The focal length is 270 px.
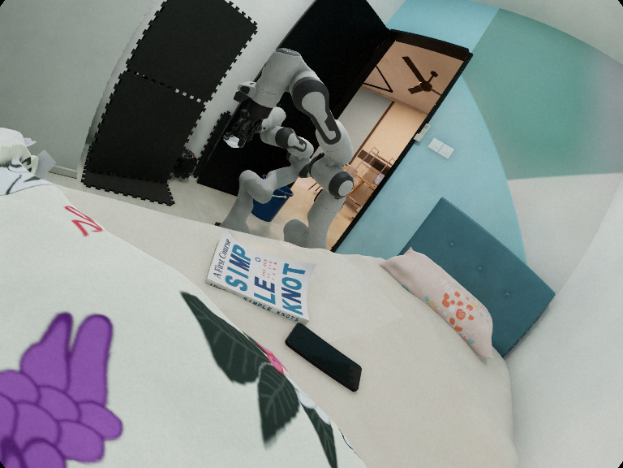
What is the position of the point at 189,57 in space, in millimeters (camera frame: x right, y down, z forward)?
(-658, -951, 1106)

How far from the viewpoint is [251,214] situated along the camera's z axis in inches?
81.71

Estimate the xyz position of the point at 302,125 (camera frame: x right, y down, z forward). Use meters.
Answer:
(-0.080, -0.929, 2.151)

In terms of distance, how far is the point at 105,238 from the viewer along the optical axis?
18.6 centimetres

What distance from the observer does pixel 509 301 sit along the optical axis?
115.6 cm

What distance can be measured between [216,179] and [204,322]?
201.2 cm

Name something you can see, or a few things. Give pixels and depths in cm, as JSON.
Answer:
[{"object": "white paperback book", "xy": [278, 280], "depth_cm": 52.7}, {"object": "black phone", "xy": [328, 356], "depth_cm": 42.7}, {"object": "pink pillow", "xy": [478, 324], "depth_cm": 93.6}, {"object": "foam mat", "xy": [101, 180], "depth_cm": 111.2}]

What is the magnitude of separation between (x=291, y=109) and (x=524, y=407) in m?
2.325

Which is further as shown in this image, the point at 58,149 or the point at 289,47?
the point at 289,47

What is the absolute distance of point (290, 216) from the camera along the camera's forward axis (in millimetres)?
2711

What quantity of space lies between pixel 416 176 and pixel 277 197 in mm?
1060

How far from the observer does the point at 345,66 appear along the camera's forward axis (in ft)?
6.484

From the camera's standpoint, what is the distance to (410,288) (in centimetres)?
111.5

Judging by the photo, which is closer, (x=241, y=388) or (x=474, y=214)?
(x=241, y=388)

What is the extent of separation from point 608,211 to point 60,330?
2.052 m

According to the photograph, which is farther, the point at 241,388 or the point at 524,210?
the point at 524,210

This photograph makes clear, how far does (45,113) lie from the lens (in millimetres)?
691

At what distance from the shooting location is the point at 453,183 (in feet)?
5.114
